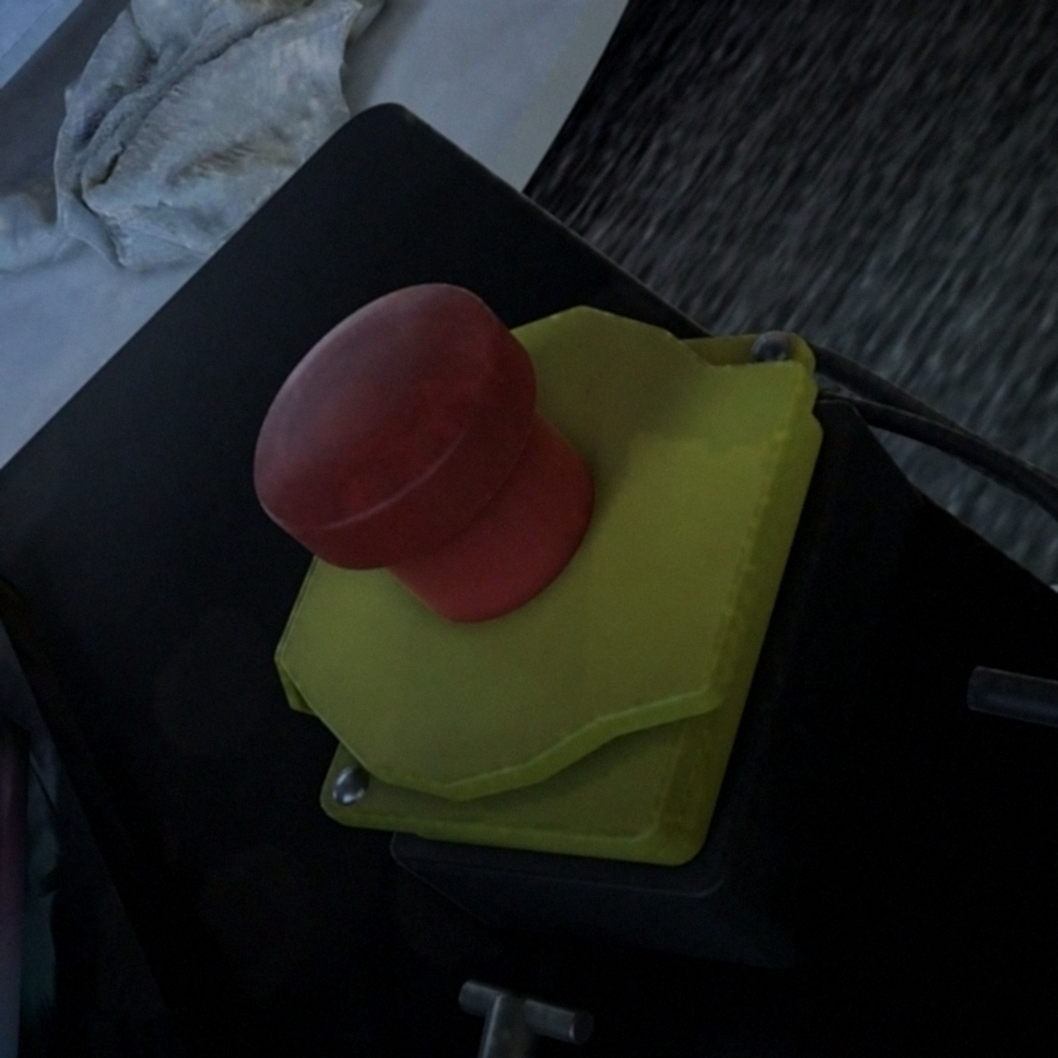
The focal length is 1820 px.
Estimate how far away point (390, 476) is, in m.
0.221
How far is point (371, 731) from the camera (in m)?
0.247
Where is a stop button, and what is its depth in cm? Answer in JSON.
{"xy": [692, 693], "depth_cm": 21.8}
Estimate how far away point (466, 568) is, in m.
0.236
